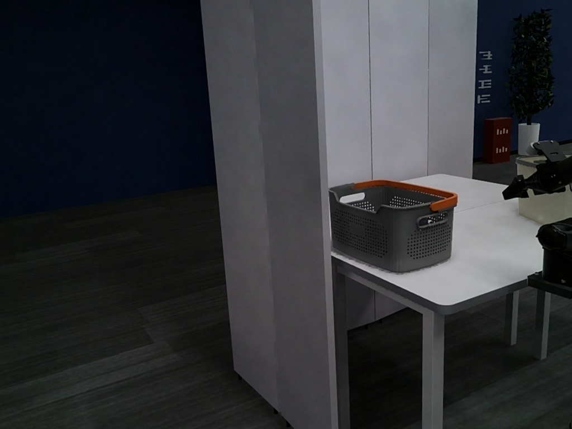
Operator: Tell me the width of the grey perforated basket seen at (379,199) in the real world.
[A] 0.6 feet
[B] 1.2 feet
Robot: B
Operator: What's the camera depth reading for the grey perforated basket seen at (379,199)?
[A] 2.9 feet
[B] 6.1 feet
Robot: B
